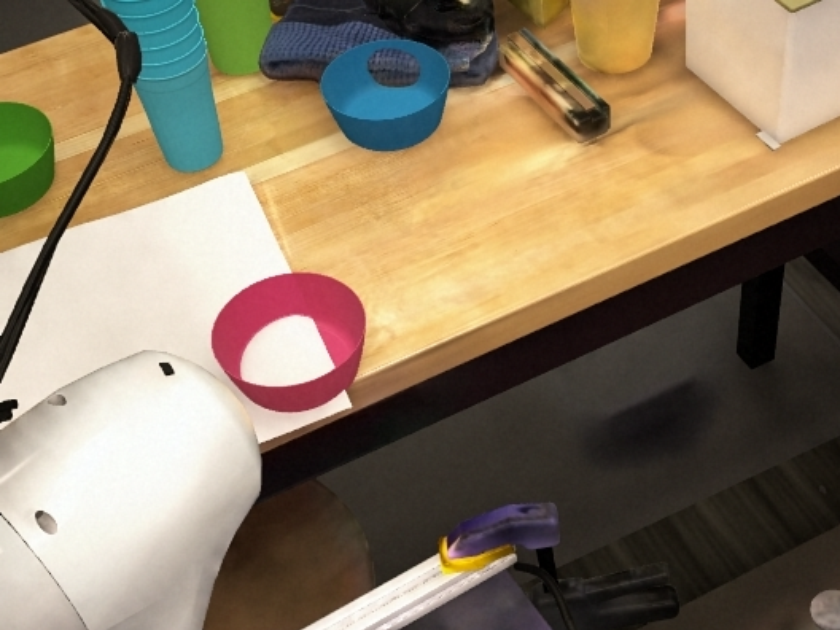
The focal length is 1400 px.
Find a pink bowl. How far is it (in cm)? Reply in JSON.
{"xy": [299, 290], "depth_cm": 112.6}
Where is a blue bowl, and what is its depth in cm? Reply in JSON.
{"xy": [349, 104], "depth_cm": 132.9}
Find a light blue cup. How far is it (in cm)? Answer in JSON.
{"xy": [199, 51], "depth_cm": 120.6}
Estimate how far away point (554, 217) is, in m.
1.215
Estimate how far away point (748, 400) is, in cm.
238.0
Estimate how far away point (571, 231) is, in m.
1.201
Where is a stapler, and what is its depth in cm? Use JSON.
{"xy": [563, 104], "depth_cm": 127.5}
